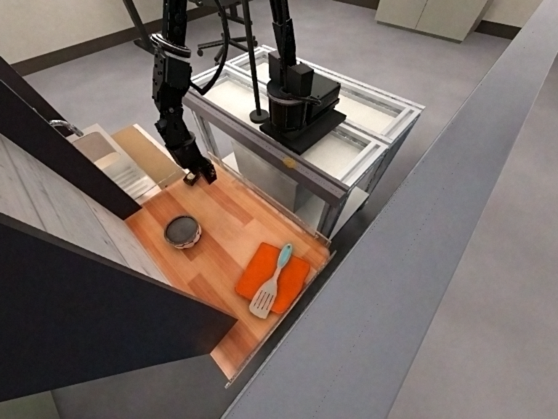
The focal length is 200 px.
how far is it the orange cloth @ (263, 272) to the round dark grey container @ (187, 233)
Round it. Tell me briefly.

About 17 cm, straight-line.

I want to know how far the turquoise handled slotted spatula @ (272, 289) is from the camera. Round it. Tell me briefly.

Somewhere near 36 cm.

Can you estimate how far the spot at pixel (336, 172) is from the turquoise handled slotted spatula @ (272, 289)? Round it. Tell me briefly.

Roughly 31 cm.

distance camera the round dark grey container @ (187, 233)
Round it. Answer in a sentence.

It's 40 cm away.

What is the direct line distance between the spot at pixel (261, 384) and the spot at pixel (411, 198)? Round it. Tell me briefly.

About 18 cm, straight-line.

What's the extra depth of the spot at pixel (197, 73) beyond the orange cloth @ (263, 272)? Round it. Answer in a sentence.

That's about 152 cm.

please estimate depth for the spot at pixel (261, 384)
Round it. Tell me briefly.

Estimated at 11 cm.

